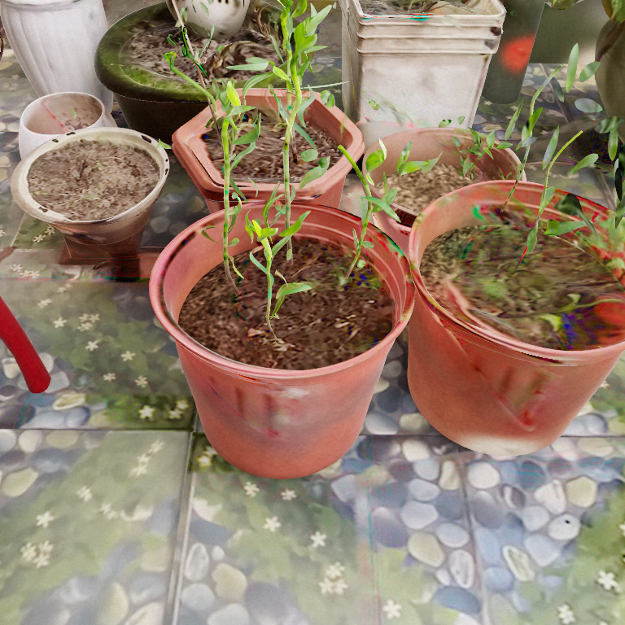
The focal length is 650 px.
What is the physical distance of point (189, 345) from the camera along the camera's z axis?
29.28 inches

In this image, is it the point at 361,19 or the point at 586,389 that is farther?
the point at 361,19

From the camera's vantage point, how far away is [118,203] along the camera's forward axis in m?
1.14

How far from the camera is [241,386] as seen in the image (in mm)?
772

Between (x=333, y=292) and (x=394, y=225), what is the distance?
0.22 metres

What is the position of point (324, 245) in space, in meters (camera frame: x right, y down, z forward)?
(0.018, -0.101, 0.981)

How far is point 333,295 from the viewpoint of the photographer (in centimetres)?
91.2

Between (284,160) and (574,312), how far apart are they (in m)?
0.42

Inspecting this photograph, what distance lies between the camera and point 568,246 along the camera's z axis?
97.0 centimetres

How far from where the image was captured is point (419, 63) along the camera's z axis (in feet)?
3.98

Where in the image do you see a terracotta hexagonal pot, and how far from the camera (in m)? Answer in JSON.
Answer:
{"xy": [207, 144], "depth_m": 1.034}

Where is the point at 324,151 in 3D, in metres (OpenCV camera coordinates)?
(0.019, -0.259, 1.054)

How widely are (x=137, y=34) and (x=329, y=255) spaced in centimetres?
69.7

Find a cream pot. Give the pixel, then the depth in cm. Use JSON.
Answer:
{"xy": [142, 210], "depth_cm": 112.4}

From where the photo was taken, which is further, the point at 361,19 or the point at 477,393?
the point at 361,19

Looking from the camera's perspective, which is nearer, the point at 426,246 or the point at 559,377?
the point at 559,377

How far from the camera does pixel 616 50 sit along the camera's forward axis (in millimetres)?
1196

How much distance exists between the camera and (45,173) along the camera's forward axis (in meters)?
1.16

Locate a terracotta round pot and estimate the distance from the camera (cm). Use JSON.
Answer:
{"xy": [323, 426], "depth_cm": 84.3}

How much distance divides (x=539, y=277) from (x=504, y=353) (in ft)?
0.57
